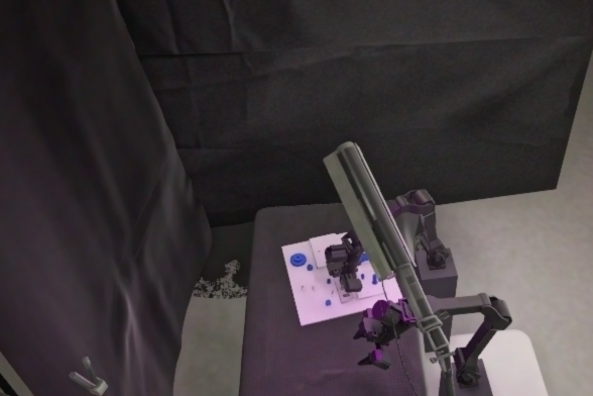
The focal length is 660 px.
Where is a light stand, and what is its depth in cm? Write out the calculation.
Position in the image: (373, 221)
Edges: (342, 143), (453, 384)
Size in pixels = √((453 − 342)² + (384 − 143)²) = 265 px
Real size ≈ 65.7 cm
Distance from the camera = focal length × real size / size in pixels = 660 × 65.7 / 265 = 163.6 cm
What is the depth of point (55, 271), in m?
1.890
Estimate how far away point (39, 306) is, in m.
1.683
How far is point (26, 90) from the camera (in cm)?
191.0
